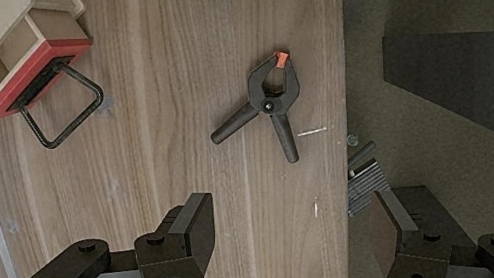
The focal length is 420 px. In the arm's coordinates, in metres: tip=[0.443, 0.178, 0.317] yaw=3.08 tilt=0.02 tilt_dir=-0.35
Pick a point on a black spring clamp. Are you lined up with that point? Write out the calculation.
Black spring clamp: at (277, 107)
Spot straight below the gripper: (294, 104)
Gap right in the image ≈ -0.017 m
Gap up in the image ≈ 0.000 m
Image right, in the arm's axes = (cos(yaw), sin(yaw)) = (cos(3.08), sin(3.08)) = (-0.998, 0.062)
Image up, in the arm's axes = (-sin(yaw), cos(yaw)) = (-0.062, -0.998)
Move = gap right × image right + gap up × image up = -0.017 × (-0.998, 0.062) + 0.000 × (-0.062, -0.998) = (0.017, -0.001) m
Target = tip + move = (0.443, 0.178) + (0.017, -0.001) = (0.460, 0.177) m
Length of the move = √(0.017² + (-0.001)²) = 0.017 m
Lined up (within 0.02 m)? 0.017 < 0.02, so yes
